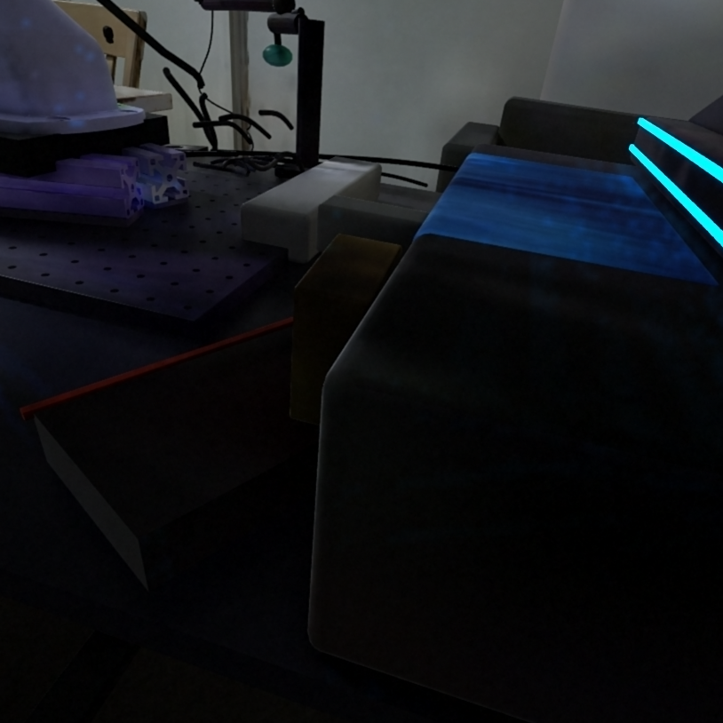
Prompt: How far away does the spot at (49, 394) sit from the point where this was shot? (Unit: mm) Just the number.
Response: 255

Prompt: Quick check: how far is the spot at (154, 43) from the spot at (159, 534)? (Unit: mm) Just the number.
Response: 587

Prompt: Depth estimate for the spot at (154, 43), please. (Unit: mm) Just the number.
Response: 562

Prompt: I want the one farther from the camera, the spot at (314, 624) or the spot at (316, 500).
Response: spot at (314, 624)

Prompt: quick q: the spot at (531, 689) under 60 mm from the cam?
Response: Nope

